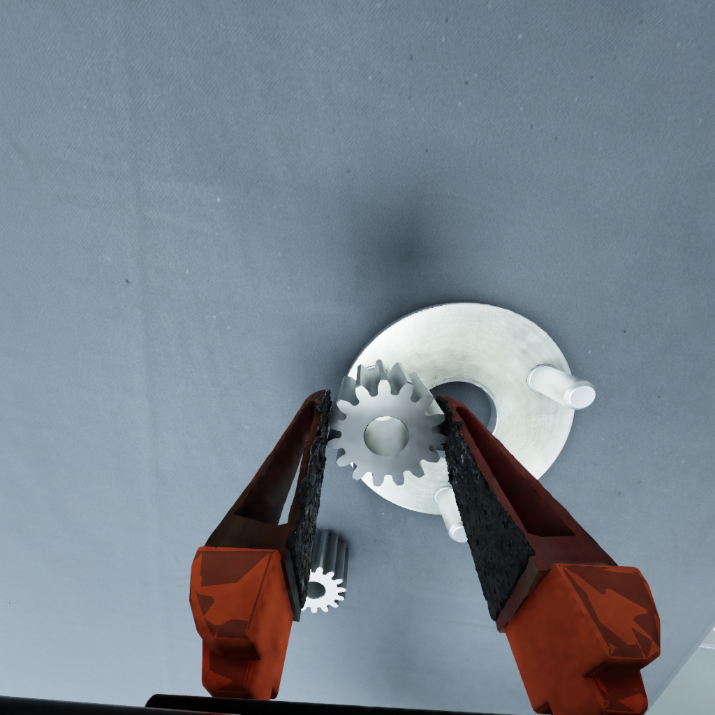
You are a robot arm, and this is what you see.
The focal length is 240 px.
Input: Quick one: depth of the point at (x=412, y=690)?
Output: about 8.7 inches
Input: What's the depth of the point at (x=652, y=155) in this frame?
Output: about 4.5 inches
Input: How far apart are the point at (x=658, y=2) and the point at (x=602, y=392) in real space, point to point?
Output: about 6.9 inches
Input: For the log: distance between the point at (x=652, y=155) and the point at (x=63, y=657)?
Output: about 22.1 inches
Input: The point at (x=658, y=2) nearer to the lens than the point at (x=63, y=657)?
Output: yes
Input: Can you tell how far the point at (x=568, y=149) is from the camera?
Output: about 4.5 inches
